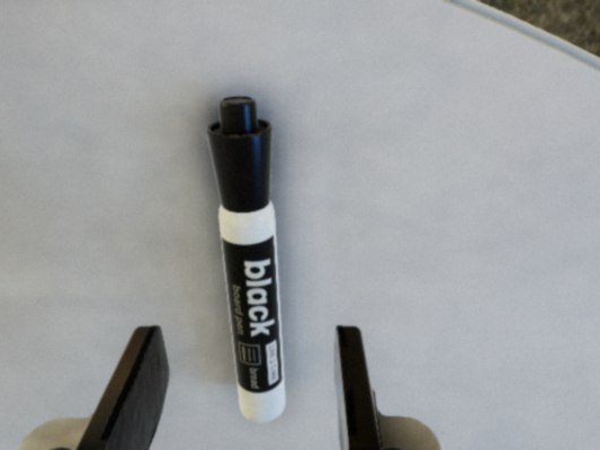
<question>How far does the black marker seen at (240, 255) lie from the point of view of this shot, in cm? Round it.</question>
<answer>Roughly 13 cm</answer>
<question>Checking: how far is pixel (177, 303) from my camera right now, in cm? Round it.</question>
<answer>Roughly 16 cm</answer>
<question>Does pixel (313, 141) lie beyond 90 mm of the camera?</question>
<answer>Yes</answer>
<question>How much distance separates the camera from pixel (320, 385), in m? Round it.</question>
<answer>Roughly 0.18 m</answer>
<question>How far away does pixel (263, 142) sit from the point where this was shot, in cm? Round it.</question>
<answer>Roughly 12 cm</answer>
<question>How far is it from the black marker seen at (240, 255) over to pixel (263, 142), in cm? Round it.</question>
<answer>Roughly 4 cm</answer>
